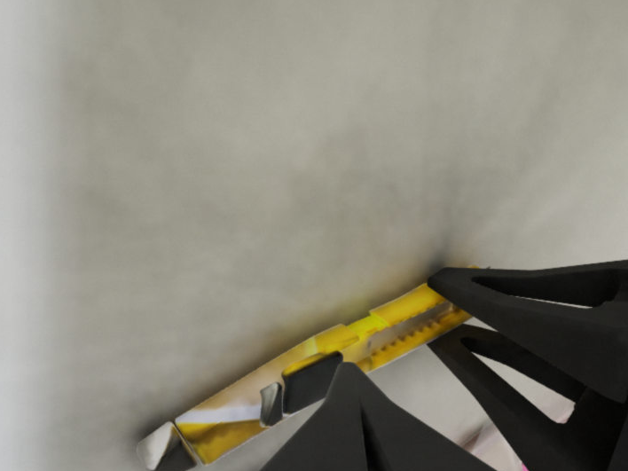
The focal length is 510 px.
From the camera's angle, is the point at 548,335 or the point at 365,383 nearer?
the point at 365,383

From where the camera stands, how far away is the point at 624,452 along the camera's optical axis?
135 mm

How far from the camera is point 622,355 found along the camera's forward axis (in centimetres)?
12.8

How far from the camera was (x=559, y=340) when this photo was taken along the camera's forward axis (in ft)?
0.47

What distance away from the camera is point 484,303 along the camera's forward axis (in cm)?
16.8

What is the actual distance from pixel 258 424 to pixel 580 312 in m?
0.10

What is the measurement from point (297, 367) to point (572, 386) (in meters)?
0.11

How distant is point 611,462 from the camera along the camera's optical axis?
0.14m

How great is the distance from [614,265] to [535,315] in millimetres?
46

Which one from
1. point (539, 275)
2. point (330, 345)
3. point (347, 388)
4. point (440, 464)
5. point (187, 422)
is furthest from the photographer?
point (539, 275)

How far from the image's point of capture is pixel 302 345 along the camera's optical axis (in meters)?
0.16

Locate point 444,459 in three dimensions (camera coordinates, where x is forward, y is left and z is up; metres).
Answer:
(0.082, -0.021, -0.036)

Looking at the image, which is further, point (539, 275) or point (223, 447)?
point (539, 275)

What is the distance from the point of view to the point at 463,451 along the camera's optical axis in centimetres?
8.5

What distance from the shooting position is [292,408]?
0.511ft

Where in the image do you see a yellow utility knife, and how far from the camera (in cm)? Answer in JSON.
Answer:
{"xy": [254, 398], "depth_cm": 14.7}

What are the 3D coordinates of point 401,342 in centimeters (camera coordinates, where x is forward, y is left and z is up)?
(18.5, -3.2, -3.9)
